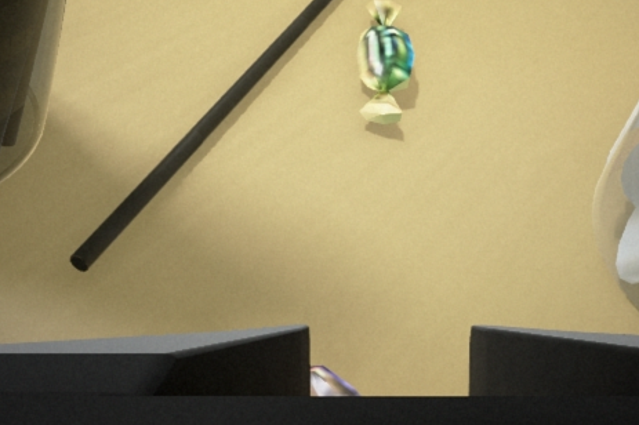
Report fingertip-to-black straw at <164, 171> range. (in inches) Tell me briefly. Estimated at 5.9 inches.
Report fingertip-to-green wrapped candy at <384, 73> range. (in inches) Tell me briefly. Estimated at 7.7 inches.
